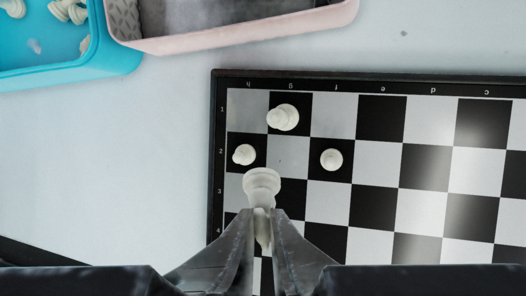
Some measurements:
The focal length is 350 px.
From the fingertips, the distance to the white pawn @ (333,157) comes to 10.8 cm.
